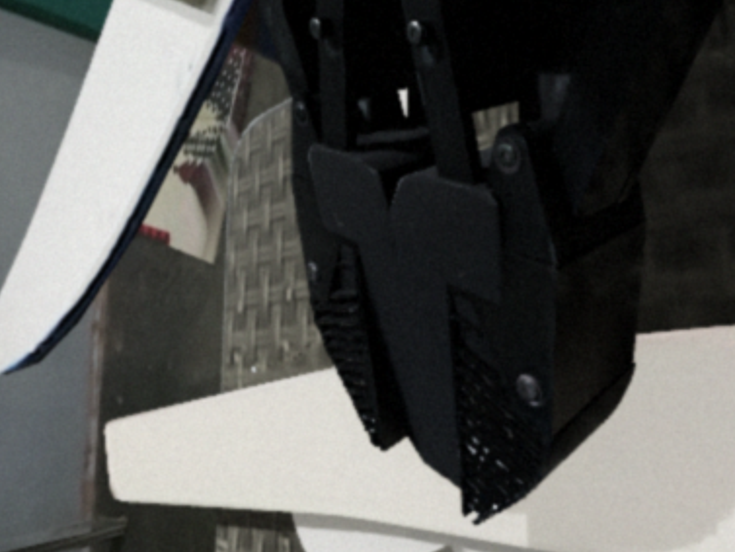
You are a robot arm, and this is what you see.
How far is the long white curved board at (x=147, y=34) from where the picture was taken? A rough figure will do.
The camera is separated from the long white curved board at (x=147, y=34) by 41 cm.
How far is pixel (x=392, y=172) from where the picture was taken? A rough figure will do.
The camera is separated from pixel (x=392, y=172) by 12 cm.
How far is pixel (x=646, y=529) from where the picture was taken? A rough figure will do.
The camera is separated from pixel (x=646, y=529) by 12 cm.
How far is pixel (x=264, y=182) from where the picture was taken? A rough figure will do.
The camera is separated from pixel (x=264, y=182) by 29 cm.
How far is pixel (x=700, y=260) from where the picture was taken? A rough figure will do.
The camera is separated from pixel (x=700, y=260) by 14 cm.
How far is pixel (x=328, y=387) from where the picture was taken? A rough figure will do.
The camera is separated from pixel (x=328, y=387) by 21 cm.
